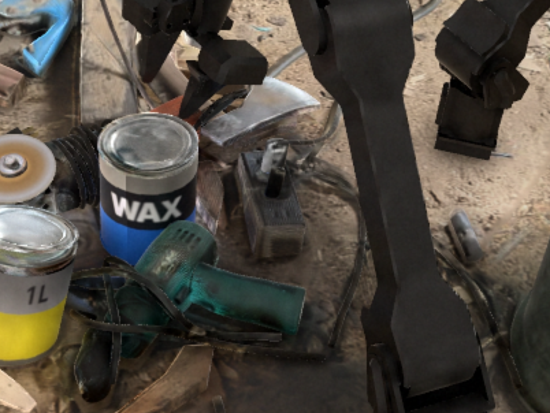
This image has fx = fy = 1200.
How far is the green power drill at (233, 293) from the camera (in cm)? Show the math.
Real size ≈ 15.6 cm
Edges: (149, 244), (296, 330)
Apparent size = √((296 − 149)² + (330 − 244)²) = 170 px
Depth = focal length × real size ÷ apparent size = 1200 × 15.6 ÷ 170 = 110.1 cm
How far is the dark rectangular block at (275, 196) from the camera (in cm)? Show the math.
Real size ≈ 5.5 cm
Edges: (243, 203), (296, 193)
Apparent size = √((296 − 243)² + (203 − 193)²) = 54 px
Depth = focal length × real size ÷ apparent size = 1200 × 5.5 ÷ 54 = 122.2 cm
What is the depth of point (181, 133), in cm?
114.4
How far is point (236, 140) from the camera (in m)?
1.258
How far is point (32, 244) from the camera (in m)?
1.018
